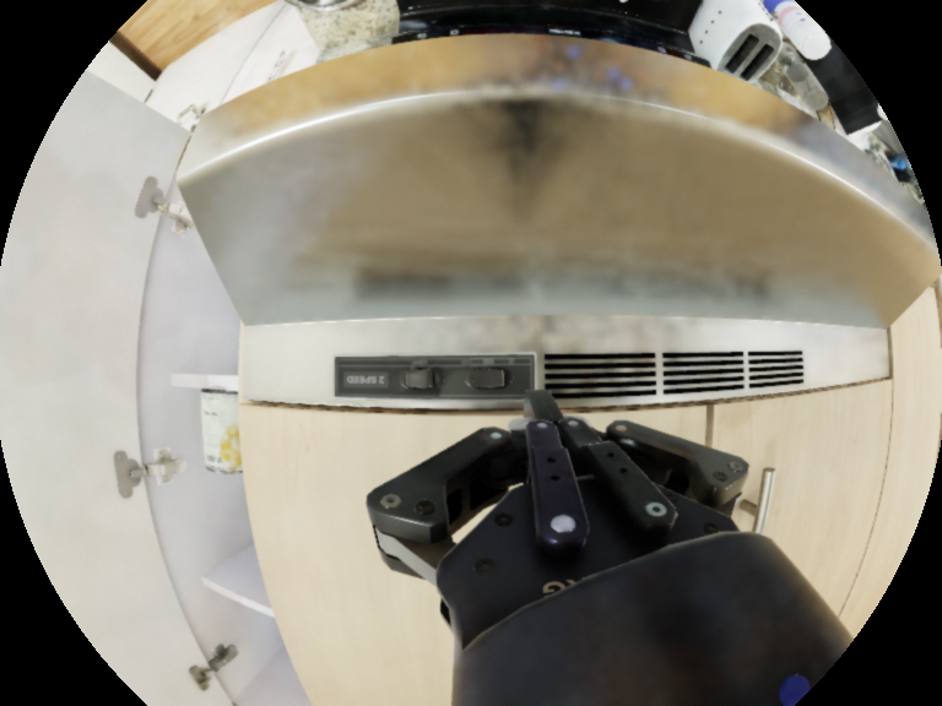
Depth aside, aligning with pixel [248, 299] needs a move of 19.7 cm left and 5.6 cm up.
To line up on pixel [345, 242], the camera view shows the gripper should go up.
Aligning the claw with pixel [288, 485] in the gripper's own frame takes 17.9 cm left and 9.0 cm down.
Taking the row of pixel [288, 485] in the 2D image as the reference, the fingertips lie above it.
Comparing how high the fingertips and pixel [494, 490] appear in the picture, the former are higher.
